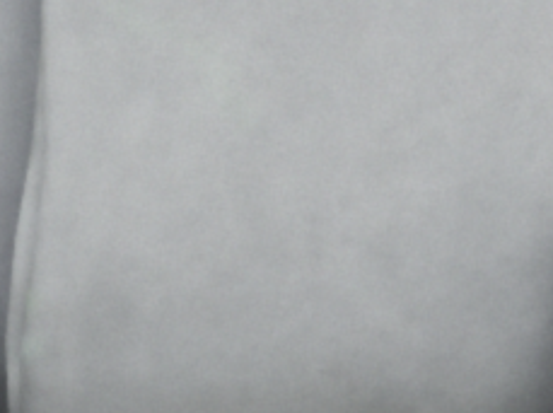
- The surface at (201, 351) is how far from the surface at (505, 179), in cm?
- Close to 1.8 centimetres.
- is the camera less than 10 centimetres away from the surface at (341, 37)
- Yes.
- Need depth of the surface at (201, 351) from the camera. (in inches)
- I'd estimate 2.8 inches.
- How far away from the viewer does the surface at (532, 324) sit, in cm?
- I'd estimate 7.8 centimetres.
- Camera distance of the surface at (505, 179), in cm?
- 7.2 centimetres.
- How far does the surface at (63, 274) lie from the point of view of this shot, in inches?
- I'd estimate 2.6 inches.
